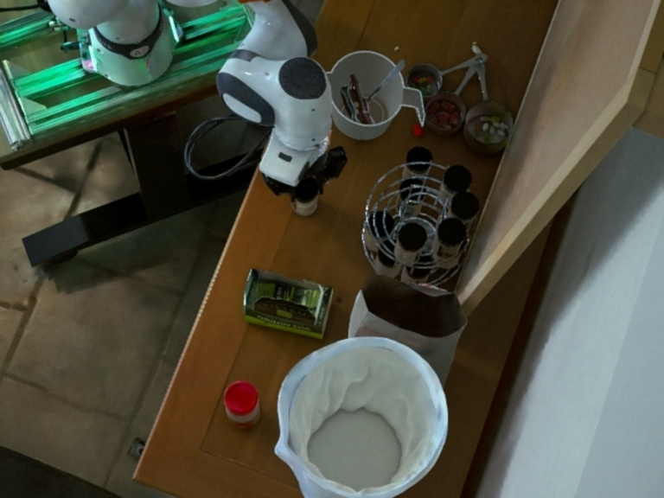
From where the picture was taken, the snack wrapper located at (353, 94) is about 256 centimeters away.
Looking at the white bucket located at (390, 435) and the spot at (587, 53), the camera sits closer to the spot at (587, 53).
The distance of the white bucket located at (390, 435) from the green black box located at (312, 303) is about 25 centimeters.
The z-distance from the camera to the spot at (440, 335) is 238 centimeters.
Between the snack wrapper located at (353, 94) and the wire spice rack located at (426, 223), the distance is 25 centimeters.
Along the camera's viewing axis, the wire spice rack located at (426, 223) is 258 centimeters out.
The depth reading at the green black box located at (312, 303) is 248 centimeters.
